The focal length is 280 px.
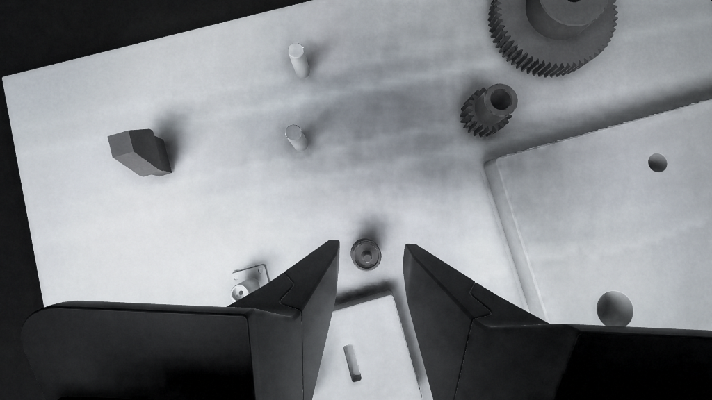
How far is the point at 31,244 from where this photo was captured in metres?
0.147

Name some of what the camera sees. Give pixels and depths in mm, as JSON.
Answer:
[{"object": "small grey block", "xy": [133, 155], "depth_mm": 121}, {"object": "small round grey fitting", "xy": [366, 251], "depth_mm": 129}, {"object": "small grey gear", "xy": [487, 107], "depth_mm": 128}]

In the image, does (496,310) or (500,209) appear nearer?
(496,310)

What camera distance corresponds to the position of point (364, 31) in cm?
15.3

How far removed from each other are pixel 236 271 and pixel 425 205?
10.2 cm

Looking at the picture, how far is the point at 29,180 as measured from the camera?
0.143m

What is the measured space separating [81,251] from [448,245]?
0.606ft

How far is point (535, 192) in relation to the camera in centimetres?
13.3

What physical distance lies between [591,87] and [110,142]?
237mm

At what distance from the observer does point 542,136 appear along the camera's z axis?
149 mm

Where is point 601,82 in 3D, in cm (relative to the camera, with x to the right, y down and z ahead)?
(13.3, -6.4, 15.2)

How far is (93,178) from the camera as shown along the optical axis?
0.472 ft

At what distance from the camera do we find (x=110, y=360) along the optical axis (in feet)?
0.118

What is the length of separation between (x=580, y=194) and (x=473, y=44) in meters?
0.094

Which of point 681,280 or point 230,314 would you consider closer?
point 230,314

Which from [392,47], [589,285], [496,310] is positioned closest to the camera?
[496,310]

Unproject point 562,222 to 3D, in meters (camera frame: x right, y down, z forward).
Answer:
(0.097, 0.011, 0.132)

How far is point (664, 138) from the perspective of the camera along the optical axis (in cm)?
13.6
